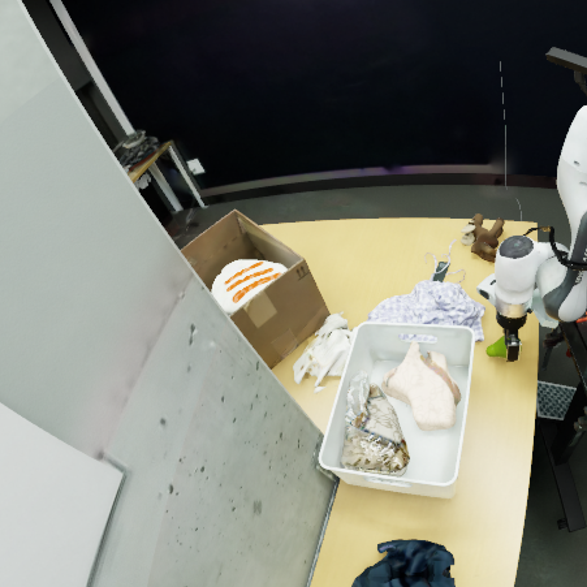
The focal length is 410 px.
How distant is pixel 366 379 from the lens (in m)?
0.92

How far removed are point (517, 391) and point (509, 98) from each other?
2068 mm

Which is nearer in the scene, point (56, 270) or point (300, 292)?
point (56, 270)

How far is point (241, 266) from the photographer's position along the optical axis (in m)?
1.28

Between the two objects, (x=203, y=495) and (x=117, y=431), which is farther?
(x=203, y=495)

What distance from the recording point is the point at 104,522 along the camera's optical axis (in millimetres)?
363

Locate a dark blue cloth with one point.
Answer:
[427, 579]

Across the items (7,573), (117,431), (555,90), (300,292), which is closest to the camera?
(7,573)

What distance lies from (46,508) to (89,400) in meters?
0.12

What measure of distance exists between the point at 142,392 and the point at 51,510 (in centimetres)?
16.8

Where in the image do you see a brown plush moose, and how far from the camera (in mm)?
[487,249], 1155 mm

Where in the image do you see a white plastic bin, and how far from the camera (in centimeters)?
(444,454), 84.7 centimeters

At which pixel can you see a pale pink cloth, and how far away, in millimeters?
[418, 387], 925 millimeters

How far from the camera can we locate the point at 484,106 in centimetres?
222.2

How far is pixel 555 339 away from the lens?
0.90 metres

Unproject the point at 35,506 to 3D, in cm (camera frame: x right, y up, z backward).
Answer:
(-25.3, -17.8, -29.5)

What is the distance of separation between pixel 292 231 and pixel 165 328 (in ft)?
4.12

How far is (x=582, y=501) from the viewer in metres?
1.15

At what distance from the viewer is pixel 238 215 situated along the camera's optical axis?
1.42m

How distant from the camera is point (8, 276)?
300mm

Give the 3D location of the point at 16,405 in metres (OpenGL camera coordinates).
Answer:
(-0.252, -0.082, -0.299)
